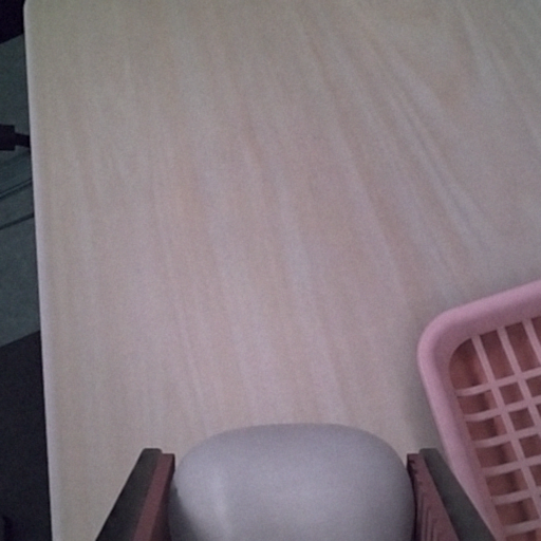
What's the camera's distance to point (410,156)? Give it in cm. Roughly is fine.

I'd say 30 centimeters.

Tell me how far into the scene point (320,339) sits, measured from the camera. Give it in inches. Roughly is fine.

About 11 inches from the camera.

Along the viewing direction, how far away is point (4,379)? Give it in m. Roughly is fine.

Estimated at 0.74 meters.

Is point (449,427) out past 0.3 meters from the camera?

No.

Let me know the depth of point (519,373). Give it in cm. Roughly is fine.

The depth is 23 centimeters.

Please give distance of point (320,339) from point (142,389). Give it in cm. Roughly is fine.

It's about 9 centimeters.

